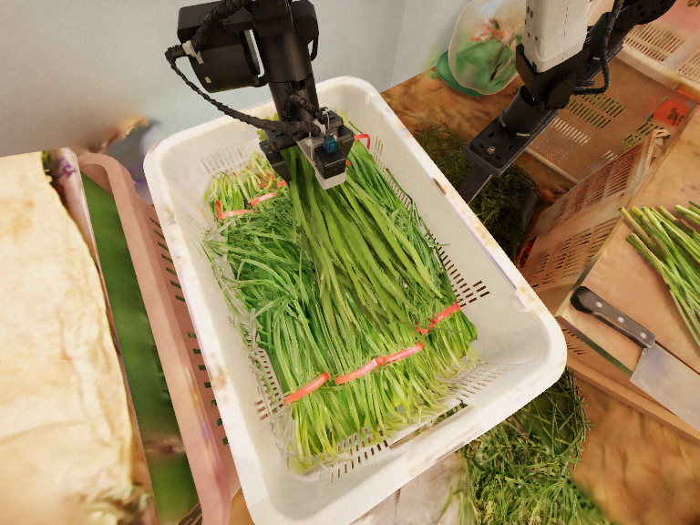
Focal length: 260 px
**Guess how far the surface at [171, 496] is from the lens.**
Around 318 mm.

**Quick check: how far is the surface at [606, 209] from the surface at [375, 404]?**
Around 605 mm.

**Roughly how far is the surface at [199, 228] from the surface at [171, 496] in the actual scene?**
Around 417 mm.

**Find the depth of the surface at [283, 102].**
Around 317 mm.

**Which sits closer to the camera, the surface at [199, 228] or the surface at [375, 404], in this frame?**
The surface at [375, 404].

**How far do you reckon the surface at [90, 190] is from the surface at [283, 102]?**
Around 406 mm.

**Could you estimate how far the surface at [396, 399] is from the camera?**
Around 429 mm.

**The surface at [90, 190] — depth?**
Around 456 mm.

